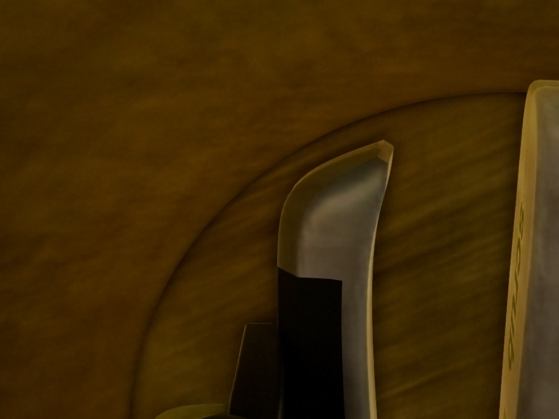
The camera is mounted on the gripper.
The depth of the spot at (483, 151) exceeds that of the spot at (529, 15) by 1.1in.
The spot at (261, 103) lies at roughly 5.8in from the camera.
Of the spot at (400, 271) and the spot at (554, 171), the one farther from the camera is the spot at (400, 271).
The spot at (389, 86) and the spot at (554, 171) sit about 1.8in from each other.
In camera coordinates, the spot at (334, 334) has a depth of 5.7in.
